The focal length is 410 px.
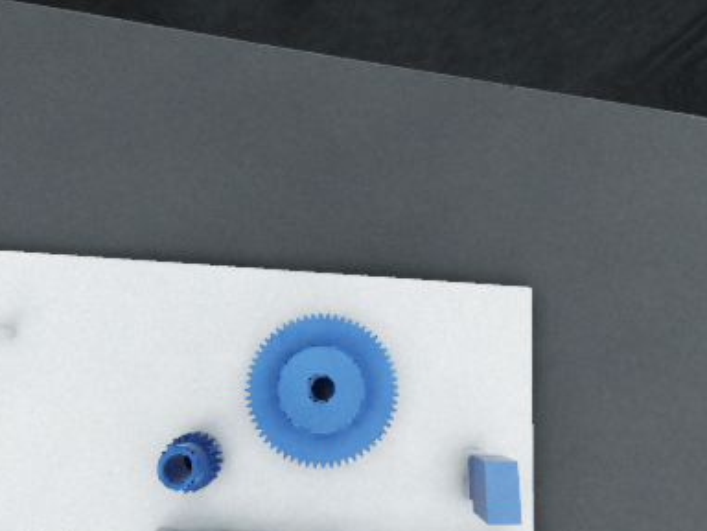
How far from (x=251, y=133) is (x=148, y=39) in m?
0.079

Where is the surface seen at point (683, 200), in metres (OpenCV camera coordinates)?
(0.161, -0.029, 0.212)

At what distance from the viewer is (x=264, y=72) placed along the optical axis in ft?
0.749

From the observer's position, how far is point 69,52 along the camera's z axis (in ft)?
0.751

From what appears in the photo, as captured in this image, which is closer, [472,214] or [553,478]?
[553,478]

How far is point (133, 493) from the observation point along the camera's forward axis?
15.4 centimetres

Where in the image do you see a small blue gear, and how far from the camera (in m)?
(199, 450), 0.148 m

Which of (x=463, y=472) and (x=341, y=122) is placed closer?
(x=463, y=472)

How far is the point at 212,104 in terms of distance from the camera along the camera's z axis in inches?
8.73

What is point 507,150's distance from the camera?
218mm

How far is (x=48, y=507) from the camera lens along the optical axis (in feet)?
0.497

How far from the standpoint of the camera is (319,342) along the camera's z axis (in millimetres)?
167

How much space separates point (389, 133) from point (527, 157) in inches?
2.75

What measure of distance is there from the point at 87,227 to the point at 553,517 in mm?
250

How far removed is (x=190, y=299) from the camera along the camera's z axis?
181 millimetres

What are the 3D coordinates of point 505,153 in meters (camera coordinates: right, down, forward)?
(0.075, -0.053, 0.217)

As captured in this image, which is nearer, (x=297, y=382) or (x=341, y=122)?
(x=297, y=382)

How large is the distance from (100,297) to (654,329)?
0.253 metres
